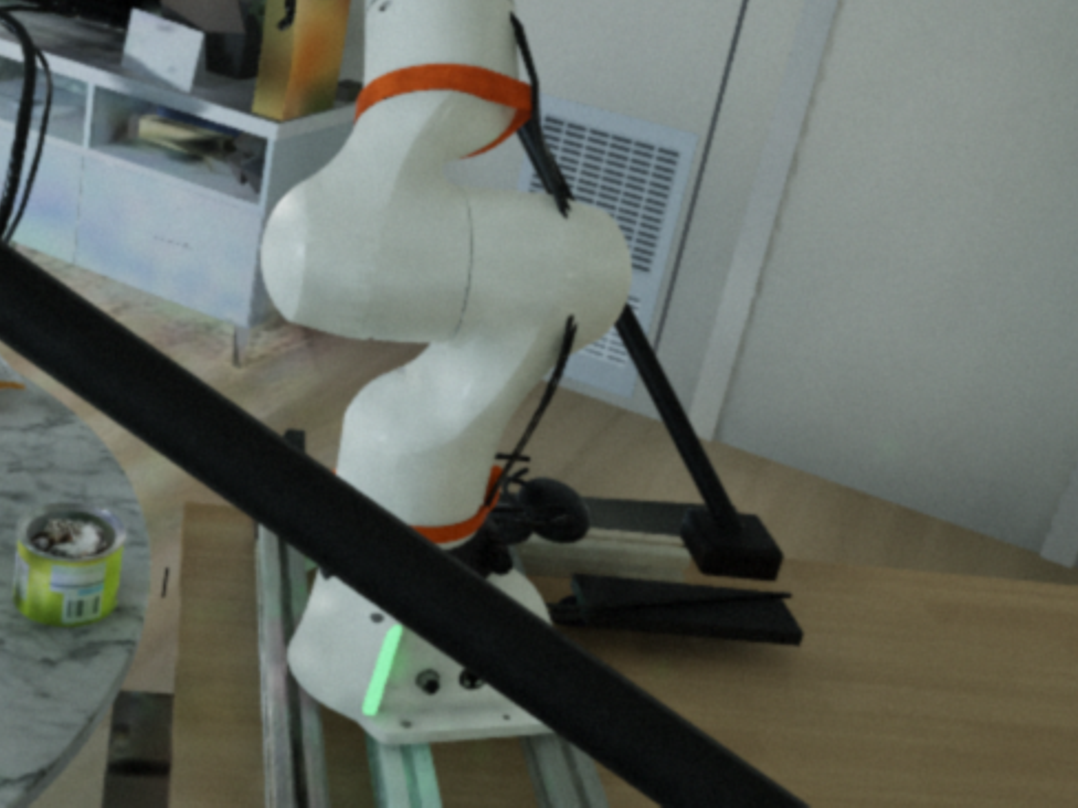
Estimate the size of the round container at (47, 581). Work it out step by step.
Actual span ≈ 10.2 cm
Edges: (66, 626), (72, 503)
Span in the image = √((72 − 66)² + (626 − 503)²) = 123 px
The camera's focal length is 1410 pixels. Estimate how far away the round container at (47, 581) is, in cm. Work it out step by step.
Depth = focal length × actual span ÷ span in the image = 1410 × 10.2 ÷ 123 = 116.9 cm
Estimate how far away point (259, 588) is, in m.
1.209
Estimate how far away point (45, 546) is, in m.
1.121
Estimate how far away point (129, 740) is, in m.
1.065
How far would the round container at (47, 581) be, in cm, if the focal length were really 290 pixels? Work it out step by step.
Depth = focal length × actual span ÷ span in the image = 290 × 10.2 ÷ 123 = 24.0 cm
